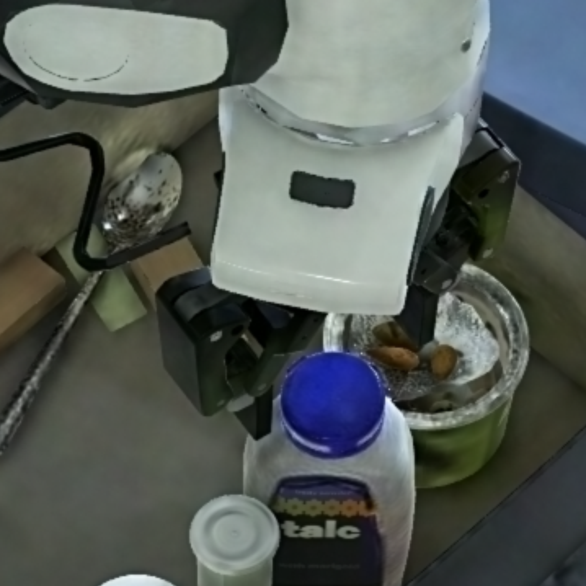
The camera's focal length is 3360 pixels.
From the lens, the wooden block near (17, 286) is about 1.5 meters away.
Looking at the spot at pixel (390, 13) and the almond near (395, 355), the camera sits closer to the spot at pixel (390, 13).
The estimated depth of the spot at pixel (128, 433) from the camera is 1.4 meters.
In this photo, of the metal utensil near (144, 190) and the spot at pixel (330, 155), the more distant one is the metal utensil near (144, 190).
The spot at pixel (23, 521) has a depth from the camera of 1.4 meters.
From the lens, the spot at pixel (570, 514) is about 1.4 meters away.
The vector from the wooden block near (17, 286) to the almond near (395, 355) has a length of 0.2 meters.
Along the camera's viewing axis, the spot at pixel (28, 472) is 1.4 meters out.
